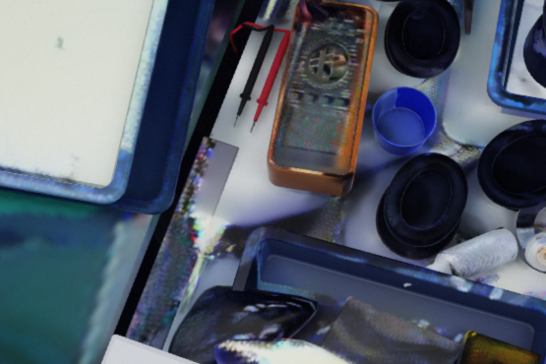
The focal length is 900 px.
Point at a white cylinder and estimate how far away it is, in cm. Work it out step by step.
Location: (485, 255)
Endpoints: (465, 241), (479, 274)
Size in pixels = sqrt((479 - 465)**2 + (274 - 241)**2) = 36 px
Actual size ~ 3.6 cm
Depth = focal length * actual size / size in pixels = 900 * 3.6 / 36 = 90.0 cm
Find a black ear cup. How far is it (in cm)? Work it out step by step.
Location: (416, 209)
Endpoints: (404, 242), (447, 156)
Size in pixels = sqrt((447 - 404)**2 + (242 - 156)**2) = 96 px
Actual size ~ 9.9 cm
Depth = focal length * actual size / size in pixels = 900 * 9.9 / 96 = 92.8 cm
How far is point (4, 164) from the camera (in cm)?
90.9
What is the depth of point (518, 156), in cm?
93.2
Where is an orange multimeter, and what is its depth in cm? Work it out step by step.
Location: (333, 72)
Endpoints: (306, 190), (336, 2)
Size in pixels = sqrt((336 - 306)**2 + (190 - 2)**2) = 190 px
Actual size ~ 20.7 cm
Depth = focal length * actual size / size in pixels = 900 * 20.7 / 190 = 98.1 cm
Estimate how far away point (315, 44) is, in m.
0.937
